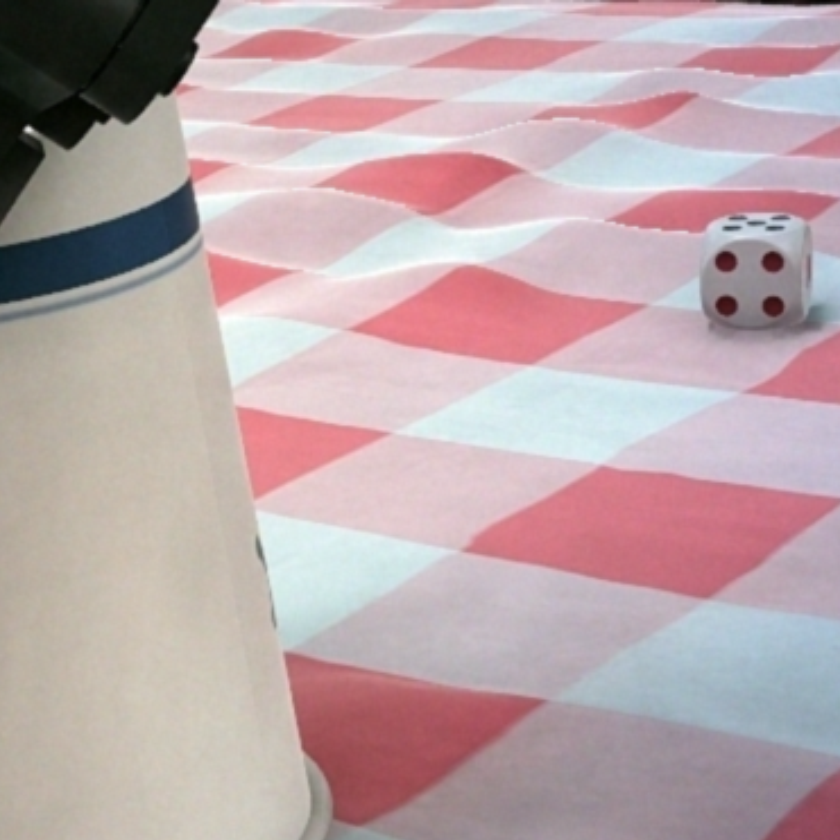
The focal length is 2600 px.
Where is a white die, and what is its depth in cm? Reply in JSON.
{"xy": [748, 247], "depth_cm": 45.6}
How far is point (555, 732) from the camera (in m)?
0.31
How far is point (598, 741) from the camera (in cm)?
30.7
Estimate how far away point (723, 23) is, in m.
0.76
